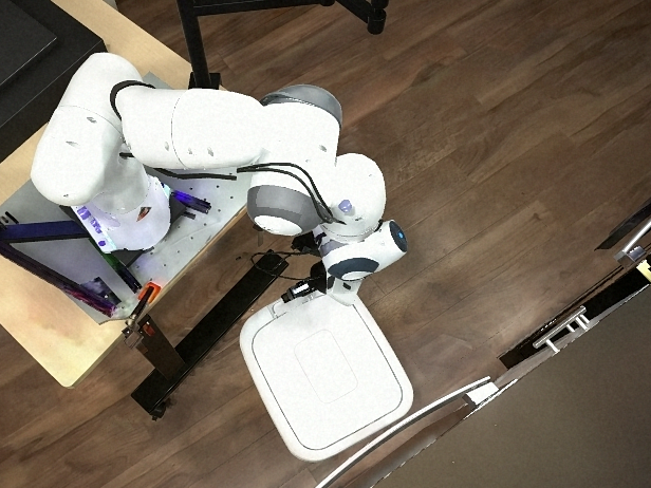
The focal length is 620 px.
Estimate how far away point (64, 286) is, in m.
1.212
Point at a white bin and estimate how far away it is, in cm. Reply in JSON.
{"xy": [327, 373], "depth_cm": 139.6}
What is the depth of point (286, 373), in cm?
140.7
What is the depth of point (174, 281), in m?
1.258
